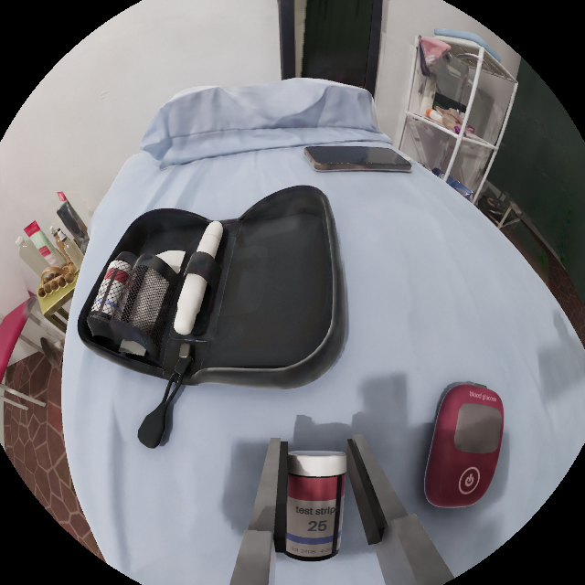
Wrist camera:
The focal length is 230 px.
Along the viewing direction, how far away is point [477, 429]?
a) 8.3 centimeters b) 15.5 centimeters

a) 8.3 centimeters

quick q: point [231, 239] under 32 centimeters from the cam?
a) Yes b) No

a) Yes

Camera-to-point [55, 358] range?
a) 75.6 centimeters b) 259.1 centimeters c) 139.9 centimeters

a) 75.6 centimeters

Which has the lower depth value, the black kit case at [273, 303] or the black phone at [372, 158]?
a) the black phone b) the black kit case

b) the black kit case

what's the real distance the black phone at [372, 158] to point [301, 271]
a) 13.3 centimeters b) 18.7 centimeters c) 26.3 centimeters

c) 26.3 centimeters

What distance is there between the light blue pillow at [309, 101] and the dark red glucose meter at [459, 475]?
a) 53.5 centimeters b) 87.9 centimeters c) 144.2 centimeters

a) 53.5 centimeters

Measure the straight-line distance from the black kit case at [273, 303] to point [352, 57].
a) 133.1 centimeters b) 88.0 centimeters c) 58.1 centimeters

b) 88.0 centimeters

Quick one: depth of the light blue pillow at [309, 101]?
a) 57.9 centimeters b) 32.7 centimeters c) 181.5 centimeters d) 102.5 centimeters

b) 32.7 centimeters

